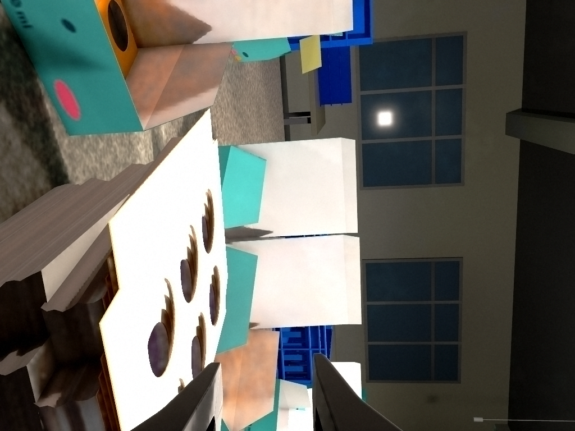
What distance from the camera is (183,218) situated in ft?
0.854

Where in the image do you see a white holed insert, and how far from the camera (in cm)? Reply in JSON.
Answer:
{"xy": [156, 206], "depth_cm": 21.3}

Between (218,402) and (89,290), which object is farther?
(89,290)

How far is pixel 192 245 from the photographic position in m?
0.301

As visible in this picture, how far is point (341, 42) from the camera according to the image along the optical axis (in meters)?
1.204

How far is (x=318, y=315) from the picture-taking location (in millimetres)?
682

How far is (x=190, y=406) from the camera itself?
0.349 ft

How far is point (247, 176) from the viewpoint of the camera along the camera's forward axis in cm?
63.5

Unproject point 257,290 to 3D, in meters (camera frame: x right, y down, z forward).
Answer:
(-0.039, 0.097, 0.642)

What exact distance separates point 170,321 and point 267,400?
1.389 feet

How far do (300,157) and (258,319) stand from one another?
23.2 centimetres

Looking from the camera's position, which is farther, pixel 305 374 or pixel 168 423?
pixel 305 374

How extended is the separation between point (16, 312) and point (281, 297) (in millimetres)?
482

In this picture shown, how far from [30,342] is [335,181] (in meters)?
0.551

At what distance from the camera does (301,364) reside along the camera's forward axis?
1392 mm

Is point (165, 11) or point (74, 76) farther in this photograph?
point (165, 11)

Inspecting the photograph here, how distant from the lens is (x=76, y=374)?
7.18 inches

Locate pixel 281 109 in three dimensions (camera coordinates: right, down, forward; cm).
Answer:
(-2.1, -34.3, 161.4)
